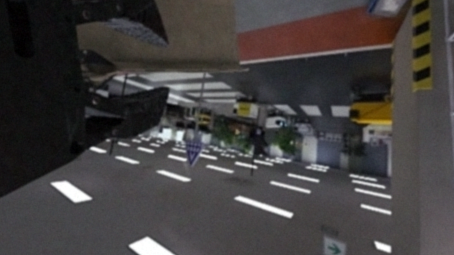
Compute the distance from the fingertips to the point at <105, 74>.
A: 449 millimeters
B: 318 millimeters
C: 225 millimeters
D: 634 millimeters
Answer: C
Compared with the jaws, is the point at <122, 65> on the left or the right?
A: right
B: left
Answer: B
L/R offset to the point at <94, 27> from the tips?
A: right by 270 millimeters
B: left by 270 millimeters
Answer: B
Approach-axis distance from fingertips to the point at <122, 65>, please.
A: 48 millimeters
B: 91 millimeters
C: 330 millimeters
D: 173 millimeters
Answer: D
